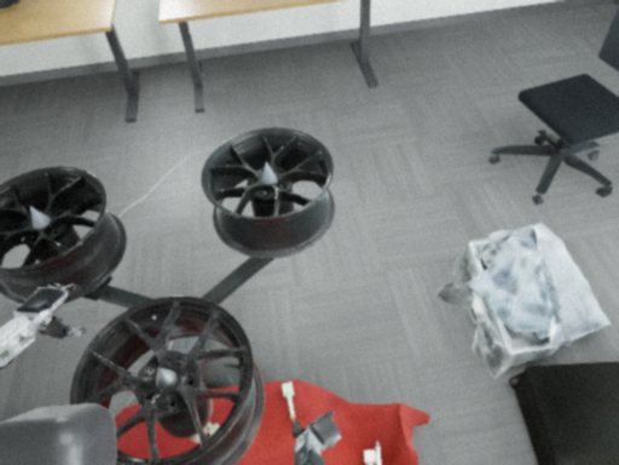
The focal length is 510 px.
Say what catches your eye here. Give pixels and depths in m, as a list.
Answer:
- crumpled plastic container (562,296): 2.269 m
- black wheel (138,327): 1.390 m

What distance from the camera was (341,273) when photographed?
2.691 m

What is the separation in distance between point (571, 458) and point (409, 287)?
3.367 ft

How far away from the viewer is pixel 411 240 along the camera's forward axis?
2.811 m

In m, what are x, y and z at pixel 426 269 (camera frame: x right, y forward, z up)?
(0.613, 2.675, -0.194)

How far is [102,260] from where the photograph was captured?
1687 millimetres

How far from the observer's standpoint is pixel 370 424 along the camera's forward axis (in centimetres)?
201.1

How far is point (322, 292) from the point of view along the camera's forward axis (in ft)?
8.582

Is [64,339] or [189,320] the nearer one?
[189,320]

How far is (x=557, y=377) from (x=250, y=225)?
1402mm

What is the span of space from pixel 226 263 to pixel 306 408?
1045 millimetres

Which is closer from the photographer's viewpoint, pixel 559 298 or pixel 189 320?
pixel 189 320

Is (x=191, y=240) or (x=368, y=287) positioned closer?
(x=368, y=287)

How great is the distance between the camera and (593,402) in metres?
1.982

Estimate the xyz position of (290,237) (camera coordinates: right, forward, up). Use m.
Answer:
(-0.062, 1.689, -0.018)

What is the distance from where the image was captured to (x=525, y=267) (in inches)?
92.26

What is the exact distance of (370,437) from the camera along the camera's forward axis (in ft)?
6.576

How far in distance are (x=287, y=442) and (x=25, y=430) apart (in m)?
1.337
